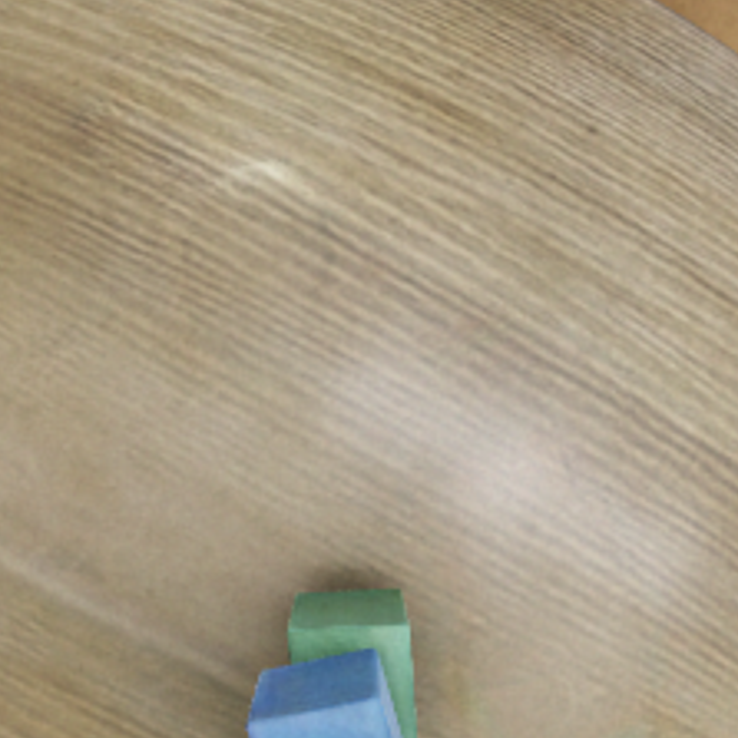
> Distance of the spot at pixel 468,398 from the lens in metres? Number only.
0.206
> Distance of the spot at pixel 537,666 relative to the spot at pixel 190,627 in metres? Number only.
0.099
> What distance is there between the green block seen at 329,623 and the spot at pixel 319,451 in metres? Number only.
0.046
> Guess how far the green block seen at 329,623 is from the lens. In metres, please. Number only.
0.180
> Please estimate how far the spot at pixel 468,398 lies from the spot at pixel 369,51. In metres, please. Number only.
0.097
> What's the distance to the spot at pixel 537,666 from the camera position in metres? Number only.
0.209
> What distance separates the spot at pixel 369,51 from the camera in metres? Number only.
0.203
